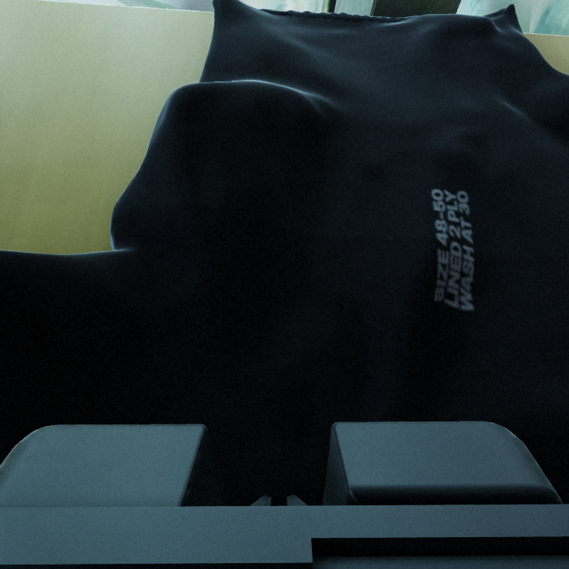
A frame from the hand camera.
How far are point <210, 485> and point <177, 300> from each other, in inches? 4.2
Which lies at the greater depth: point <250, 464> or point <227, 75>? point <227, 75>
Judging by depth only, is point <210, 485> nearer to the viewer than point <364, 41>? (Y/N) Y
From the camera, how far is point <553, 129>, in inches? 9.4
